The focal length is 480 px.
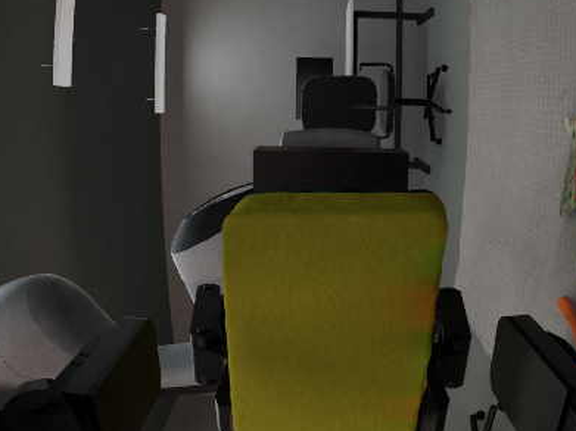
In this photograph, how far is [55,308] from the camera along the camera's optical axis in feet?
1.396

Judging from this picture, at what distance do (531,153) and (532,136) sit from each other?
20 millimetres

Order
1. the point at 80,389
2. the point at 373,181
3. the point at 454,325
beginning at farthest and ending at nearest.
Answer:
1. the point at 373,181
2. the point at 454,325
3. the point at 80,389

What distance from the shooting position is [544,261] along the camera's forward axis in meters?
0.451

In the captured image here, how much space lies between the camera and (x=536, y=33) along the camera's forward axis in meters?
0.444

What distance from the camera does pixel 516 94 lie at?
0.518m

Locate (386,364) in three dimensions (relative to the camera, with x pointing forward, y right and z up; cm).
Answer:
(13.0, 2.7, -4.3)

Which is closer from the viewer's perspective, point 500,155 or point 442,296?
point 442,296

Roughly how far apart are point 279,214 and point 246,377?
0.050m

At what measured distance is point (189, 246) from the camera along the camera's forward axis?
1.242ft

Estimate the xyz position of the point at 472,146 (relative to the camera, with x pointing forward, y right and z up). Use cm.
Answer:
(70.4, 28.7, 10.5)

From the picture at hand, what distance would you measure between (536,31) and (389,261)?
0.455m

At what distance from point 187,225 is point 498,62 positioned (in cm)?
45.5

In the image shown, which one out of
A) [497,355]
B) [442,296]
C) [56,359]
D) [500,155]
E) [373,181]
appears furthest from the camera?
[500,155]

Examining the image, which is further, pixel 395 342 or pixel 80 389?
pixel 395 342

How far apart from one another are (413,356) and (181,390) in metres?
0.353

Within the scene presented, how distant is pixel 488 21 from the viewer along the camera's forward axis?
595 millimetres

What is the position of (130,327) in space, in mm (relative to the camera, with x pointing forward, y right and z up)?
(105, -36, -26)

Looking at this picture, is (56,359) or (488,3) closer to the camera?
(56,359)

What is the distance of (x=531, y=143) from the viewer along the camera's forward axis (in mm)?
483

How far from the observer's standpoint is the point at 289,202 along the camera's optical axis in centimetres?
13.3

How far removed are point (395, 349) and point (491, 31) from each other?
1.963ft

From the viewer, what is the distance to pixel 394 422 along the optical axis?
13.6 cm
